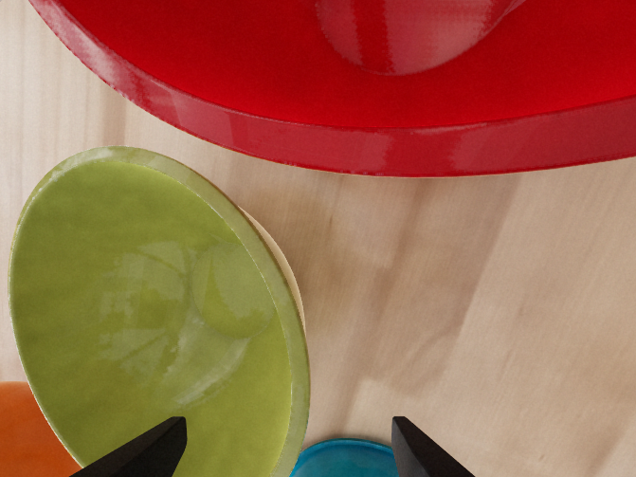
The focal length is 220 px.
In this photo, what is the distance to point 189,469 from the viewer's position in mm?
133

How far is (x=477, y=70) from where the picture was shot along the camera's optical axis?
108mm

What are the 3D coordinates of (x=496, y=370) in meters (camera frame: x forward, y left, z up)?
(0.136, -0.110, -0.080)

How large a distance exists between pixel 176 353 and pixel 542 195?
0.269 meters

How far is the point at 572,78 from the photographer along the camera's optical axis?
0.072m

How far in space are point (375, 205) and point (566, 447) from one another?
18.1cm

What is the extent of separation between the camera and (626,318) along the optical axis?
4.50 inches

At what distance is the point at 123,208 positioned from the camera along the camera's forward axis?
14.5cm

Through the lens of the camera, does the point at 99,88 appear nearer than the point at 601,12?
No

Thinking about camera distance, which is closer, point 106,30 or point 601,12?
point 106,30

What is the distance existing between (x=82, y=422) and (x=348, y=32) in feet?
0.940

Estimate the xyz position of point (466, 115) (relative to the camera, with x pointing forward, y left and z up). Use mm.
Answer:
(88, -61, 50)

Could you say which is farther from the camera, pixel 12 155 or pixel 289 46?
pixel 12 155

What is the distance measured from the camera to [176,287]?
0.631ft

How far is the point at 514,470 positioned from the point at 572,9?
0.815 feet

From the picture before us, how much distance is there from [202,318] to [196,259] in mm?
51

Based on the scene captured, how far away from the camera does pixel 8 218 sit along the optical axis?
271mm

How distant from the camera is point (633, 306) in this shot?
0.113 meters

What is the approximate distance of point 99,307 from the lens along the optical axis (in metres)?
0.167

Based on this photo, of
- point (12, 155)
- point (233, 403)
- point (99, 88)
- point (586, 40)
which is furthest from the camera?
point (12, 155)

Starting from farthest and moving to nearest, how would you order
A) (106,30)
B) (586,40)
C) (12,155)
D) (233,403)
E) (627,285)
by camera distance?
(12,155) → (233,403) → (627,285) → (586,40) → (106,30)

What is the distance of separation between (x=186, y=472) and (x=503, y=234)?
0.741 ft

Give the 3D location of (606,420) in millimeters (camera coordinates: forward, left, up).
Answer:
(123, -161, -101)
